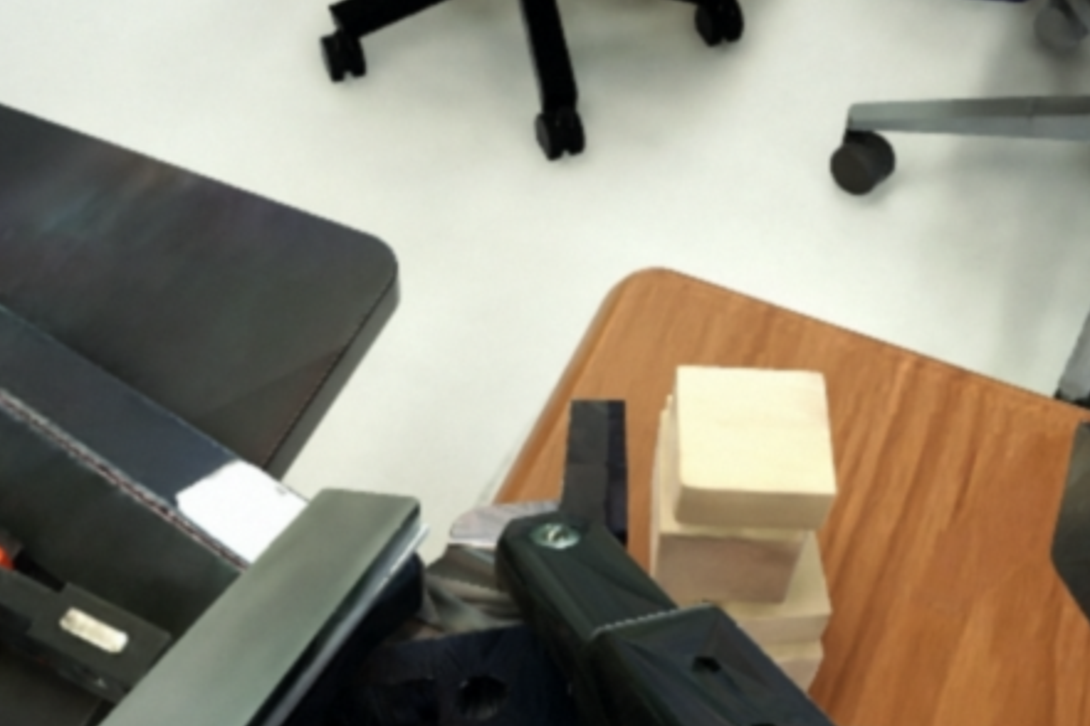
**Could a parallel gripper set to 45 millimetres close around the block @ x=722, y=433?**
yes

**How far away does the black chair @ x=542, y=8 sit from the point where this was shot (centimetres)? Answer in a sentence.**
The range from the camera to the black chair @ x=542, y=8 is 147.3 centimetres.

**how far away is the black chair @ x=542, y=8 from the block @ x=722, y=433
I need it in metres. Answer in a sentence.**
The actual distance between the block @ x=722, y=433 and the black chair @ x=542, y=8 is close to 1.330 metres.

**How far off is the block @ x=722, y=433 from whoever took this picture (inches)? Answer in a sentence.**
In this image, the depth of the block @ x=722, y=433 is roughly 9.6 inches.

